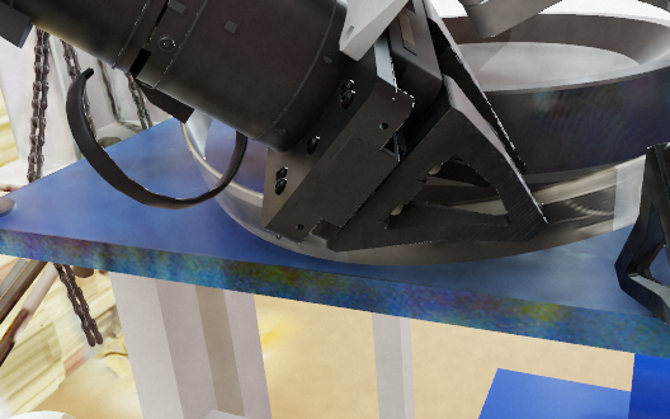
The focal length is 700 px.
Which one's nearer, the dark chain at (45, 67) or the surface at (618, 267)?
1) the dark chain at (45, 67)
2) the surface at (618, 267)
2
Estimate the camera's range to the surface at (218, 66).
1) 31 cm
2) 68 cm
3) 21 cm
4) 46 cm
3
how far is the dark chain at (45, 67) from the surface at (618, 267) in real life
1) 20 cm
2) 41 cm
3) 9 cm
2
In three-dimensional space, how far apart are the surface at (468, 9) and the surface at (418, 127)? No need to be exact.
4 cm
